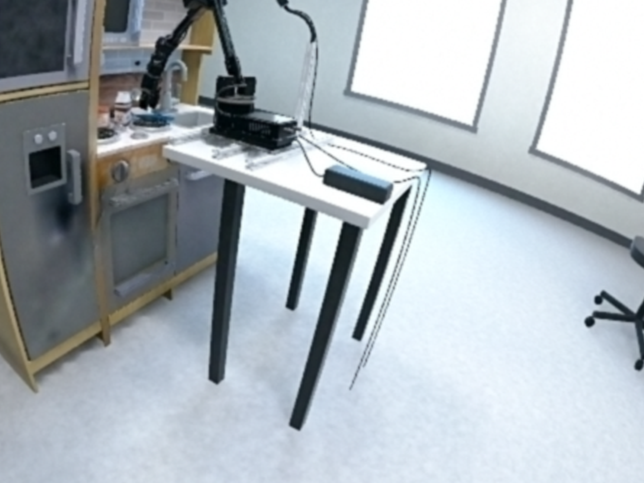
So how far away from us is the oven door at (124, 209) in this picture?
A) 0.58 m
B) 1.01 m
C) 3.02 m
D) 1.75 m
B) 1.01 m
So how far away from us is the gray fridge door at (42, 184) in this picture?
A) 1.56 m
B) 0.73 m
B) 0.73 m
So how far away from us is the point at (231, 232) in this picture?
A) 0.48 m
B) 0.87 m
B) 0.87 m
So how far away from us is the point at (314, 321) in this picture?
A) 1.45 m
B) 2.99 m
A) 1.45 m
So how far away from us is the point at (427, 247) in this picture?
A) 2.22 m
B) 3.28 m
A) 2.22 m
So how far away from us is the point at (446, 228) in this picture?
A) 2.54 m
B) 1.23 m
A) 2.54 m
Using depth, how far is the point at (427, 247) from the gray fridge door at (42, 184)?
A) 1.91 m
B) 1.19 m
C) 3.08 m
A) 1.91 m
